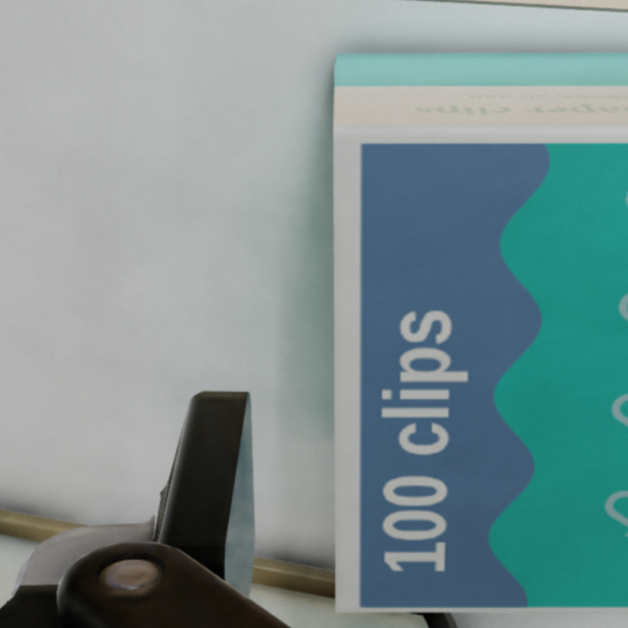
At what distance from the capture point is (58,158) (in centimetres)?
23.7

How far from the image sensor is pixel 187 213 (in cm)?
24.0

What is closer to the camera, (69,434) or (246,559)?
(246,559)

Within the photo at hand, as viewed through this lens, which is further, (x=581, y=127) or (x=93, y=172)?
(x=93, y=172)

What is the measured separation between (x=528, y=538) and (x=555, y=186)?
0.053 metres

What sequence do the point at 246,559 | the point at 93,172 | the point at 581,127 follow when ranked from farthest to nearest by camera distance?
the point at 93,172 > the point at 581,127 > the point at 246,559

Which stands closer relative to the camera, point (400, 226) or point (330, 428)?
point (400, 226)

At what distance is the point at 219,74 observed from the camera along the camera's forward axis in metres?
0.231

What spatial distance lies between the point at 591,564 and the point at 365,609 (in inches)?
1.33

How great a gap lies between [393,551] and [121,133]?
3.45 inches

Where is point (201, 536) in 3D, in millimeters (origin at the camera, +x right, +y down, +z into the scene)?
(-10, 20, 124)

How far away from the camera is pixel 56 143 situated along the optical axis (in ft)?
0.774

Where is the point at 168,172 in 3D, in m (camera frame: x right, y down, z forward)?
(-0.025, -0.025, 0.237)

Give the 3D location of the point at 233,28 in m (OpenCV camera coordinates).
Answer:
(-0.014, -0.048, 0.228)

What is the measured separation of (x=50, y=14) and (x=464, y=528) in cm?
10.9

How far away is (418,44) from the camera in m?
0.229

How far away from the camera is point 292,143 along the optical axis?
235mm

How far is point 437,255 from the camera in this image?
0.182 meters

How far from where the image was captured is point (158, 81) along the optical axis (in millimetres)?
232

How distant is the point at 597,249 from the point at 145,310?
95mm

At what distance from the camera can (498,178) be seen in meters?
0.179

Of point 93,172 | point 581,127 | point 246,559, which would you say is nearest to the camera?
point 246,559
